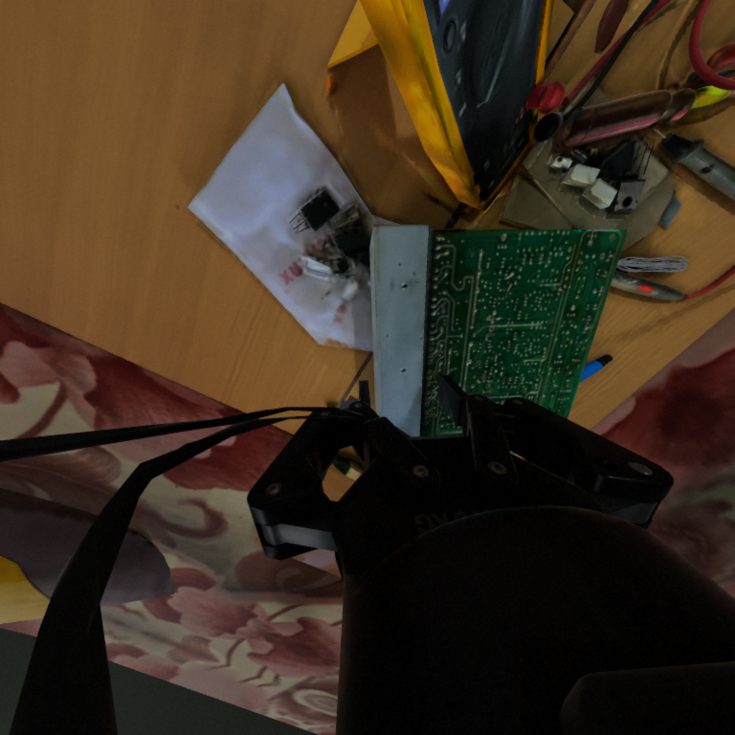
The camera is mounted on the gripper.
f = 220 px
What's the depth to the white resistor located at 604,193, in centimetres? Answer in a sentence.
From the viewpoint of this photo, the white resistor located at 604,193 is 19.8 cm away.
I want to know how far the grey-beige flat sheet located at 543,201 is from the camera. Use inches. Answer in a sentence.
Along the camera's viewing axis, the grey-beige flat sheet located at 543,201 is 8.3 in out.
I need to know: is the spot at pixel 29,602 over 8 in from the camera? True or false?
True
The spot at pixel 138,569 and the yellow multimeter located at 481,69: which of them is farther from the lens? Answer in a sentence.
In terms of distance to the camera, between the spot at pixel 138,569 and the yellow multimeter located at 481,69 the larger belongs to the spot at pixel 138,569.
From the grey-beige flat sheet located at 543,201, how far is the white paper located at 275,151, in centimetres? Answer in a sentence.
Between the grey-beige flat sheet located at 543,201 and the white paper located at 275,151, the distance is 26.1 cm.
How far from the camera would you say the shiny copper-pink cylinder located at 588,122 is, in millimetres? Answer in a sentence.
The distance from the camera to the shiny copper-pink cylinder located at 588,122 is 176 mm.
